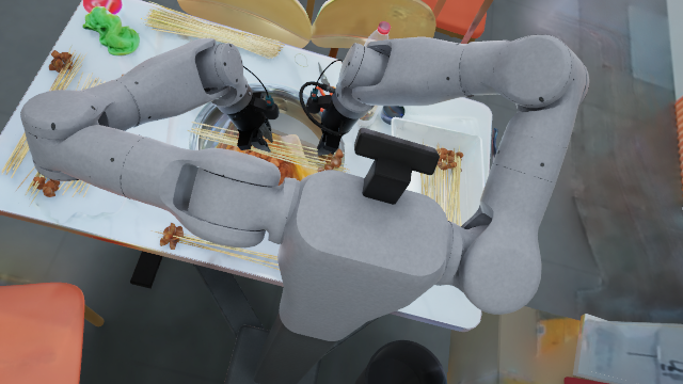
The segment joining the spot at pixel <440, 222> and the green cloth at <104, 19> has a length of 1.122 meters.
The spot at pixel <125, 161> and the spot at pixel <486, 259> are 0.512 meters apart.
From where the picture was taken, the spot at pixel <440, 208> is about 0.792 meters away.
A string stretched from the spot at pixel <440, 208> to the spot at pixel <26, 315> would measure 1.155 meters.
The green cloth at <104, 19> is at a depth of 1.451 meters.
The z-distance from the camera to the spot at pixel <26, 315> is 1.410 meters.
